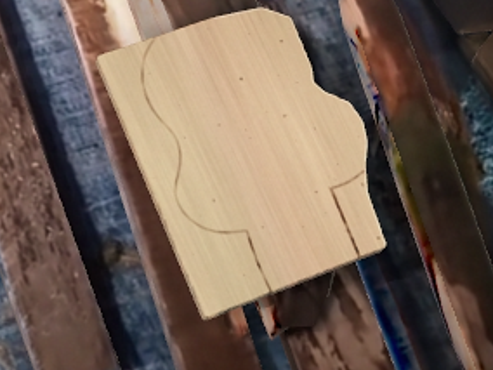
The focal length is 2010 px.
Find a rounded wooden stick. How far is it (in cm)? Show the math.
Pixel: (422, 171)
Edges: (399, 193), (457, 172)
Apparent size = √((457 − 399)² + (193 − 172)²) = 62 px
Real size ≈ 4.1 cm
Distance from the camera = focal length × real size / apparent size = 2010 × 4.1 / 62 = 132.9 cm
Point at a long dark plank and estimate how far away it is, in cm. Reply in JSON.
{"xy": [30, 223], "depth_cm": 128.7}
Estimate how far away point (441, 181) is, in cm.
131.4
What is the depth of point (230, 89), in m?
1.296
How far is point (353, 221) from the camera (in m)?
1.279
